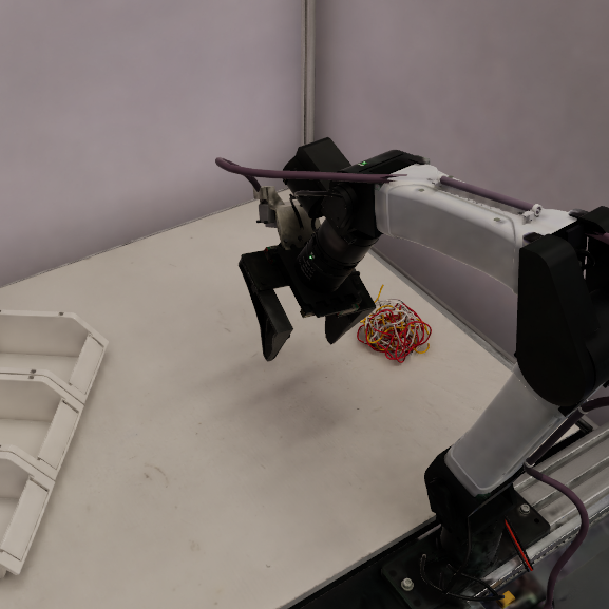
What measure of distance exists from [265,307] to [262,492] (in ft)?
0.78

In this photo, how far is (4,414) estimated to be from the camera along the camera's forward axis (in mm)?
992

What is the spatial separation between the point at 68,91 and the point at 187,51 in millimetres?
204

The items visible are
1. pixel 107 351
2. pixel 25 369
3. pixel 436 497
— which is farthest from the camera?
pixel 107 351

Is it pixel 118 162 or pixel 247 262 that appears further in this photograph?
pixel 118 162

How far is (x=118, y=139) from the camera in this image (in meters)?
1.24

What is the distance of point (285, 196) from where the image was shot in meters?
1.42

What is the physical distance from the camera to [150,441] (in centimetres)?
97.5

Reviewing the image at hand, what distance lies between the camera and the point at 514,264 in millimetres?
576

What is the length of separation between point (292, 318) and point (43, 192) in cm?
45.3

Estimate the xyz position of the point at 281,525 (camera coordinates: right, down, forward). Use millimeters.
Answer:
(-27, 255, 882)

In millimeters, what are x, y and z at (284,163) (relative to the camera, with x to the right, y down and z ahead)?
(-39, -272, 1469)

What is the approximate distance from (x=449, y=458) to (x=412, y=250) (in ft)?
1.96

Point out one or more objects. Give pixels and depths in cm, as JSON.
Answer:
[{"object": "white bin", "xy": [67, 337], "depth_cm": 106.6}]

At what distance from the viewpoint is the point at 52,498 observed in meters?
0.91

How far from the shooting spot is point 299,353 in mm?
1101

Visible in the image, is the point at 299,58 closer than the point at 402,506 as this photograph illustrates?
No

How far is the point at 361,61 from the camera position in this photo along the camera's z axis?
48.38 inches
